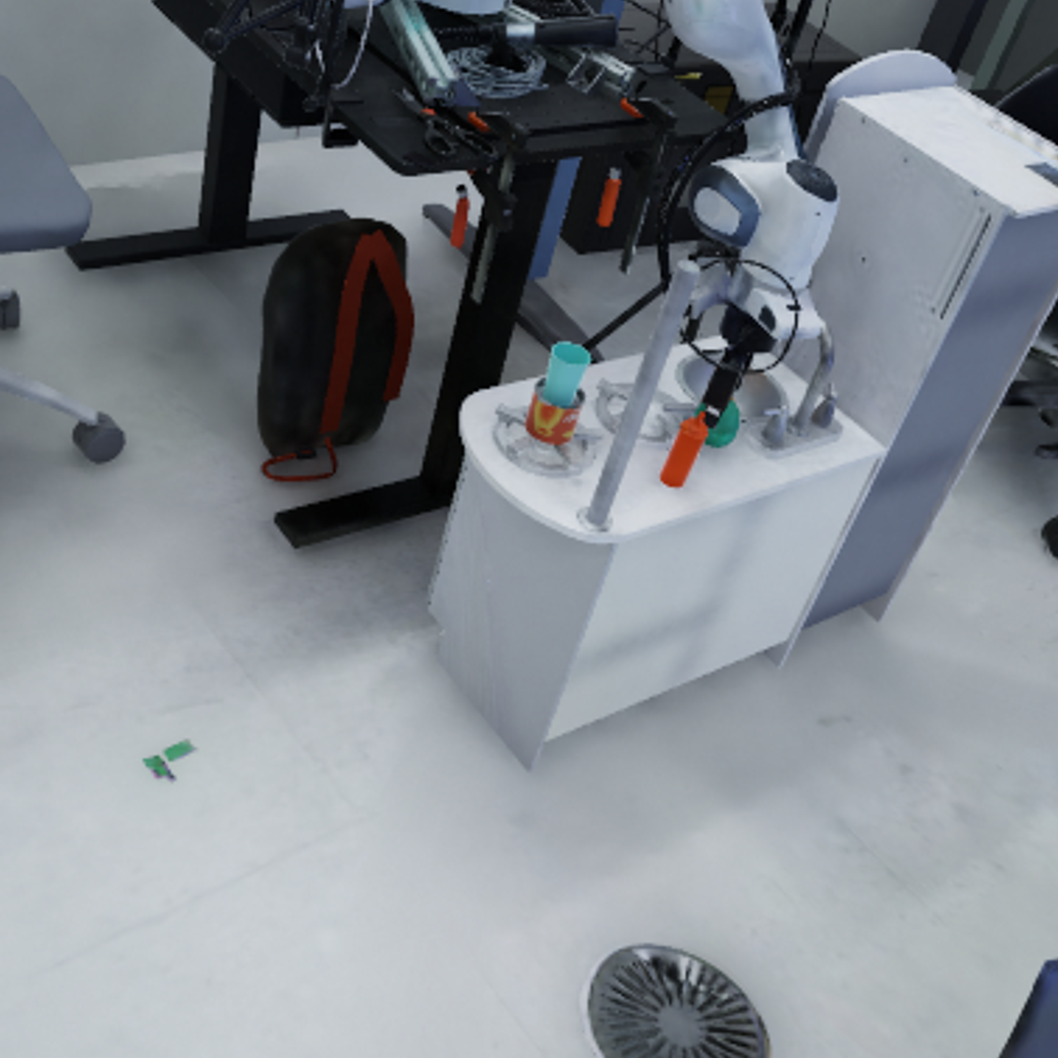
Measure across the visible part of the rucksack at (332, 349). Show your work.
True size ≈ 24.5 cm
Edges: (261, 349), (411, 349)
Apparent size = 411 - 261 = 150 px
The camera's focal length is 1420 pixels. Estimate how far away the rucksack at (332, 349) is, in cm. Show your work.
Depth = focal length · true size / apparent size = 1420 · 24.5 / 150 = 231.9 cm
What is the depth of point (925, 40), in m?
3.254
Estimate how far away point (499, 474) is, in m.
1.718
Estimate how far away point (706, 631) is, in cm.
200.8
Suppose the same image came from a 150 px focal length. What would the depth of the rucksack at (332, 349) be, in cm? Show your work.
Depth = focal length · true size / apparent size = 150 · 24.5 / 150 = 24.5 cm
